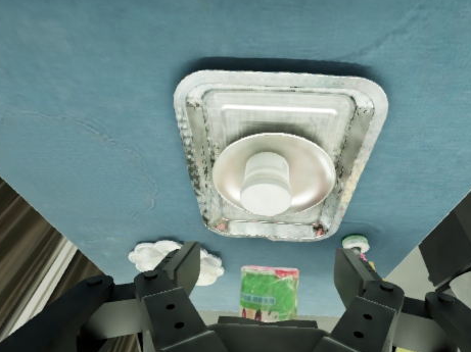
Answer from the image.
- Looking down the gripper's axis, how far ahead of the tips is the small white tub at x=269, y=161 in centimetres?
- about 12.7 cm
- Looking down the gripper's axis, how far ahead of the tips is point x=213, y=200 in centimetres?
- about 19.2 cm
- Looking down the gripper's axis, how far ahead of the tips is point x=268, y=223 in centimetres?
- about 23.3 cm
- Looking down the gripper's axis, how far ahead of the tips is point x=218, y=178 in centimetres?
- about 15.8 cm
- side-to-side offset of point x=213, y=200 from fingertips
In centimetres, please.
- 7.2 cm left
- In the wrist camera image, what side-to-side and up-down translation aligns the tool tip with the small white tub at x=269, y=161 in centimetres?
- 0.1 cm right; 4.6 cm up
- sideways move needed to align with point x=218, y=178 in centimetres?
- 5.8 cm left
